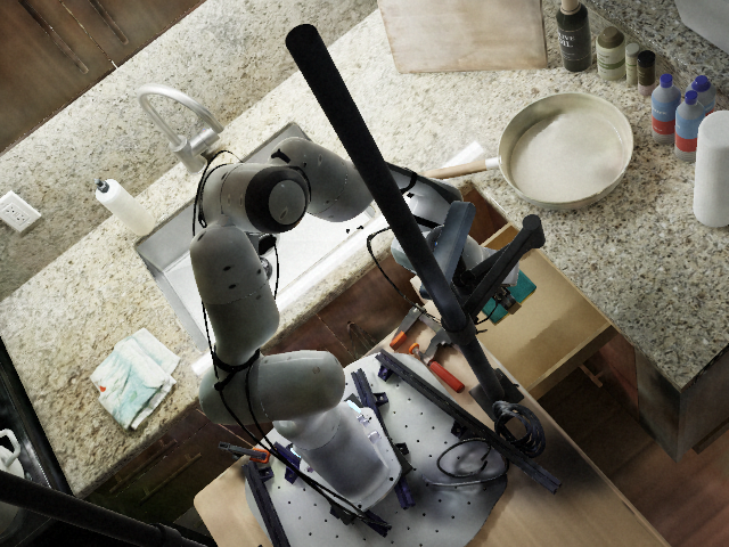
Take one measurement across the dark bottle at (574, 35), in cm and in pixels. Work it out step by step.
Actual size ≈ 7.2 cm
Edges: (558, 37), (590, 34)
Size in the image = sqrt((590 - 558)^2 + (37 - 34)^2) = 32 px
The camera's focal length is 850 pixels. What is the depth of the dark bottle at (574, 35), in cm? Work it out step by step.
Depth = focal length * actual size / size in the image = 850 * 7.2 / 32 = 191.2 cm
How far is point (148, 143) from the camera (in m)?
2.126
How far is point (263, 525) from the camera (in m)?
1.727
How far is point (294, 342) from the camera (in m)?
2.025
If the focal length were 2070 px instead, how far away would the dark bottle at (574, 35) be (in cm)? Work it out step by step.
Depth = focal length * actual size / size in the image = 2070 * 7.2 / 32 = 465.8 cm
